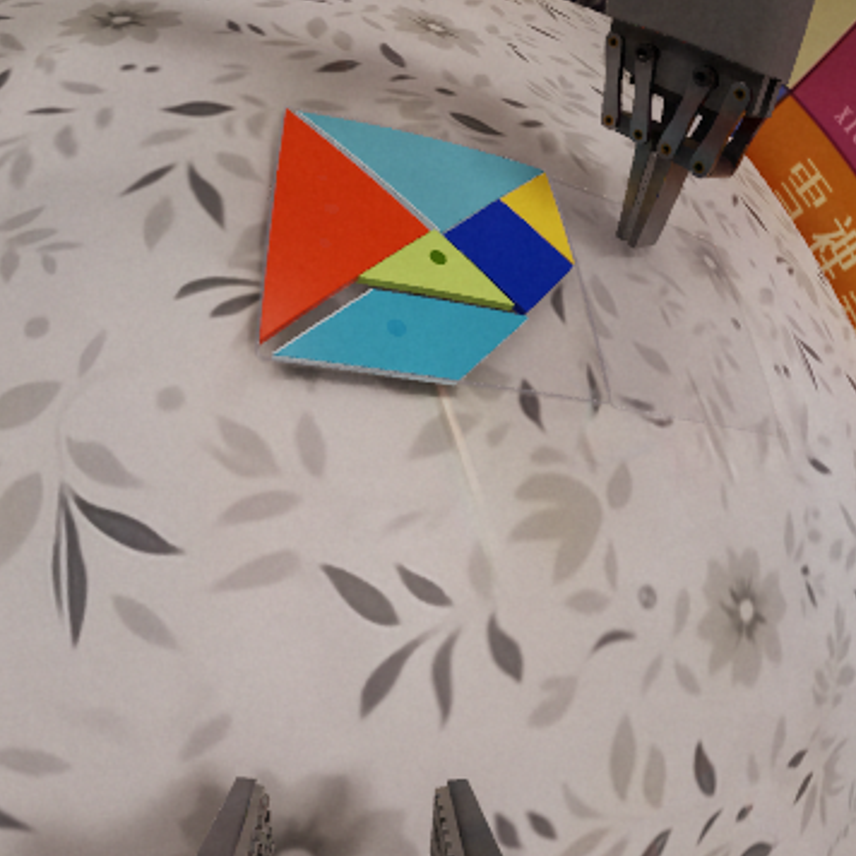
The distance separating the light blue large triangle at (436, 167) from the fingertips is 0.26m.
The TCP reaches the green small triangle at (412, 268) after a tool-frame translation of 0.02m right, 0.15m up and 0.11m forward.
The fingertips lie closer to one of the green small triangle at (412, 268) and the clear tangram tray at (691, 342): the green small triangle.
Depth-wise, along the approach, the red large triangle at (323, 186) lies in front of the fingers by 0.11m.
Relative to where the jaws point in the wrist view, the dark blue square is 0.18m up.
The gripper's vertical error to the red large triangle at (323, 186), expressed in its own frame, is 0.19m up.
